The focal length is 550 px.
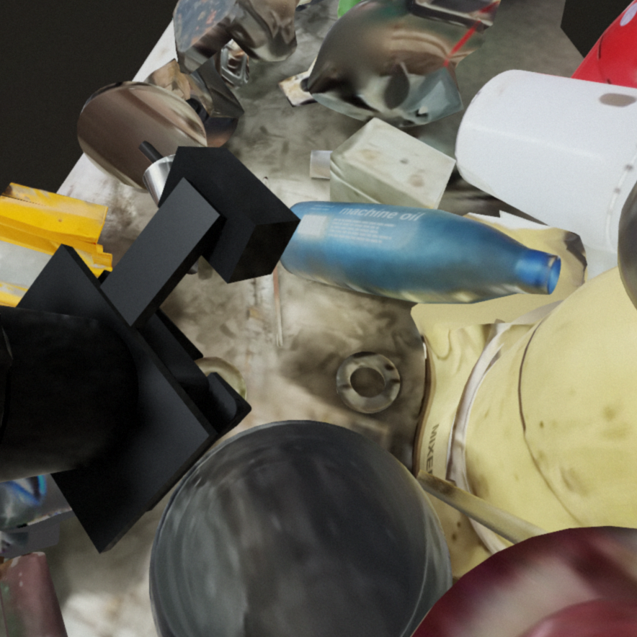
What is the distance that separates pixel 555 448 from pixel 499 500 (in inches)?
3.30

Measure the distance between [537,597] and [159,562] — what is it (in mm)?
193

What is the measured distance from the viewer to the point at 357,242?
0.486m

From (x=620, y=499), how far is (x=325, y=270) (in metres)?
0.314

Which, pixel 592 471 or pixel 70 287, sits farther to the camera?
pixel 592 471

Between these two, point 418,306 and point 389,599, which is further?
point 418,306

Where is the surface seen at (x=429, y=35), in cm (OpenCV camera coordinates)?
(10.5, -27.0, 54.8)

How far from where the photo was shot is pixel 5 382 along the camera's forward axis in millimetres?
138

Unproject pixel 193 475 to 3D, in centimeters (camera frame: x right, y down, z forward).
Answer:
(-7.1, 8.9, 30.0)

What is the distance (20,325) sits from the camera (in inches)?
6.16

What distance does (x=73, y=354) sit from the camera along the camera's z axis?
0.549 feet

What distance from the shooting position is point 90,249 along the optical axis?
1.464 ft

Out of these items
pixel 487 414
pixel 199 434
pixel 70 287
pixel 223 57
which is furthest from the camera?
pixel 223 57

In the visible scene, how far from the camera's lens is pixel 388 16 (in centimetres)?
55.0

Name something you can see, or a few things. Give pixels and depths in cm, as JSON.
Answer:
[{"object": "blue plastic bottle", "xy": [376, 264], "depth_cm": 47.7}, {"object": "dark grey cup", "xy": [268, 535], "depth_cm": 33.1}]

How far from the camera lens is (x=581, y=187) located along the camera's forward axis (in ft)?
1.411

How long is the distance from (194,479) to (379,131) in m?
0.369

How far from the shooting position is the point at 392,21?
55.0 centimetres
